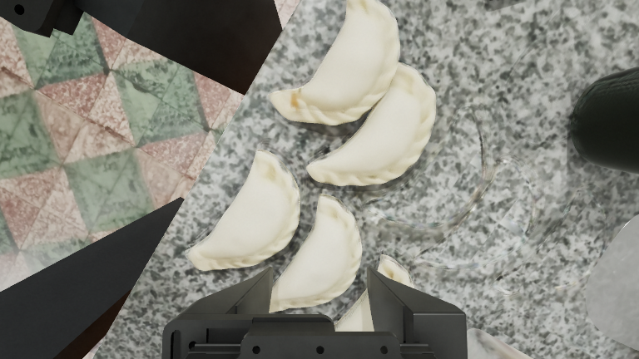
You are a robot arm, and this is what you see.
[request] How much extra depth does the spot at 97,325 have over the uncooked empanada @ 385,131? Tell me briefly.
[reply] Roughly 35.0 cm.
[request] Give the depth of the spot at 403,338 relative to the camera. Answer in a sentence.
[reply] It's 11.7 cm away.
[request] Hey, which is nearer the camera, the spot at 338,211 or the spot at 102,331? Tell me briefly.
[reply] Should be the spot at 338,211.
[request] So how far away from us is the spot at 413,336 in this picture? Answer in a sentence.
[reply] The spot at 413,336 sits about 10.9 cm away.
[request] Is the separation between the spot at 591,101 and the camera under 10 cm? (yes/no)
[reply] no
[request] What's the 3D distance the uncooked empanada @ 385,131 to the spot at 102,331? Tell me briefly.
[reply] About 73.1 cm.
